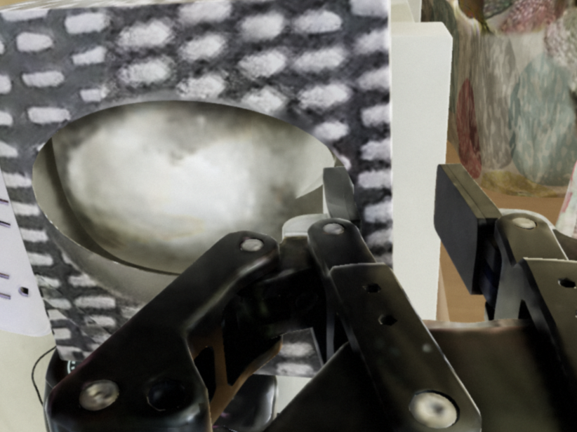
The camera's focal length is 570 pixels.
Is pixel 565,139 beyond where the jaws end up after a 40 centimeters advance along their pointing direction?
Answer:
no
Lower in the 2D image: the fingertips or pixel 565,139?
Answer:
the fingertips
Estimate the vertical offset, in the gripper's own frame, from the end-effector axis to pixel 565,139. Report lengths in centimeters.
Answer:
down by 7.6 centimeters
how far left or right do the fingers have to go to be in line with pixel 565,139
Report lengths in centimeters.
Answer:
right by 19.0 centimeters
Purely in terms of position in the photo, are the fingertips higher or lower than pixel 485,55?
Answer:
lower
